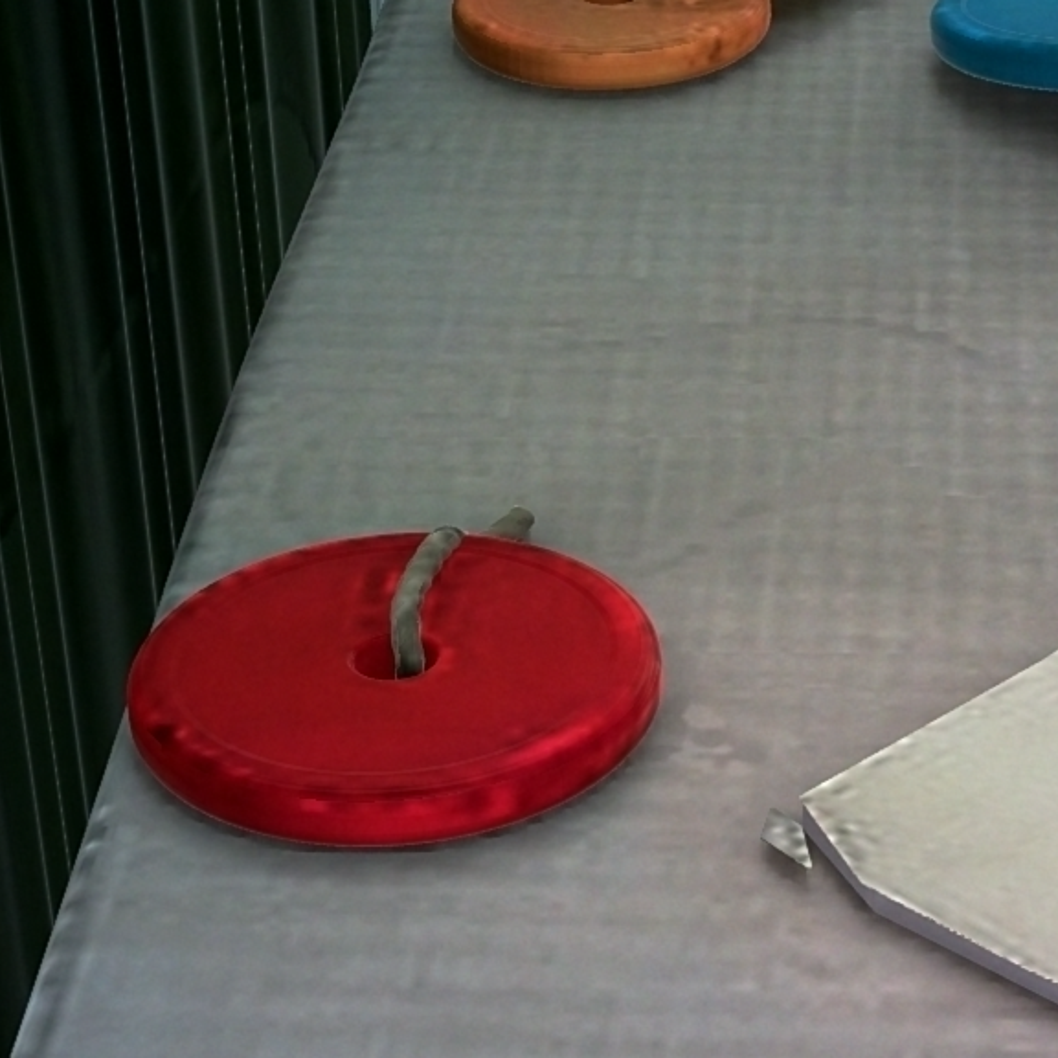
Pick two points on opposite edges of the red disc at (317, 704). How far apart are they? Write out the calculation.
Real span ~ 9.8 cm
Edge pixels: (133, 740), (659, 638)
Apparent span = sqrt((659 - 133)**2 + (740 - 638)**2) = 536 px
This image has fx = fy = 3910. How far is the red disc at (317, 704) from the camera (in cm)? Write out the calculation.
Distance from the camera = focal length * real span / apparent span = 3910 * 9.8 / 536 = 71.5 cm
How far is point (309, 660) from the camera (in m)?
0.72
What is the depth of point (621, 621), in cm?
73.2
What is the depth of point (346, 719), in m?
0.70
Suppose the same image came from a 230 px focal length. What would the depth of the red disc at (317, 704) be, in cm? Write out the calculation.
Distance from the camera = focal length * real span / apparent span = 230 * 9.8 / 536 = 4.2 cm
